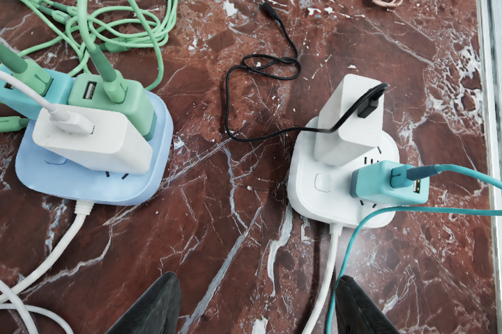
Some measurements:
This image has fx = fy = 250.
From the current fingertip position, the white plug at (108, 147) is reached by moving 8.5 centimeters to the left, 2.6 centimeters up and 6.8 centimeters forward.
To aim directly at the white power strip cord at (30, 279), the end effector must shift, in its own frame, down.
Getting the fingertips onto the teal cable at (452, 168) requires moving 10.2 centimeters to the right, 2.0 centimeters up and 5.7 centimeters forward.
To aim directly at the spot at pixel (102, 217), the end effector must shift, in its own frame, down.
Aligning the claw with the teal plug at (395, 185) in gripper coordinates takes 9.3 centimeters to the right and 1.0 centimeters down.
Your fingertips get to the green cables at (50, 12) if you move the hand 20.2 centimeters to the left, 9.8 centimeters up and 22.3 centimeters forward.
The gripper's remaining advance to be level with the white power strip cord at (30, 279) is 6.1 centimeters.
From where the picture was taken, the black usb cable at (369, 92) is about 13.5 centimeters away.
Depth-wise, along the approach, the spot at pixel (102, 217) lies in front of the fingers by 10.4 centimeters.
